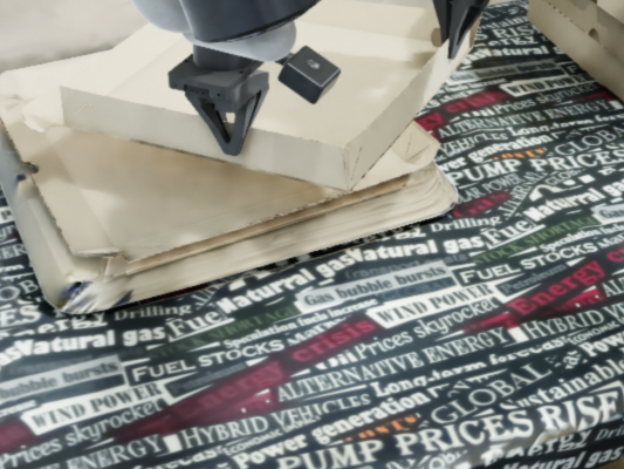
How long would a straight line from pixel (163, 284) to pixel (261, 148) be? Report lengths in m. 0.18m
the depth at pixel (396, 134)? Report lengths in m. 1.27m
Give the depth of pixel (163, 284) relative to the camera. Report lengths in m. 1.28m
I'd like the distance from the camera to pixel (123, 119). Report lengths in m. 1.28m
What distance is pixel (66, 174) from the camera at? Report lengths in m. 1.40m
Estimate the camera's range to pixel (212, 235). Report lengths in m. 1.28m
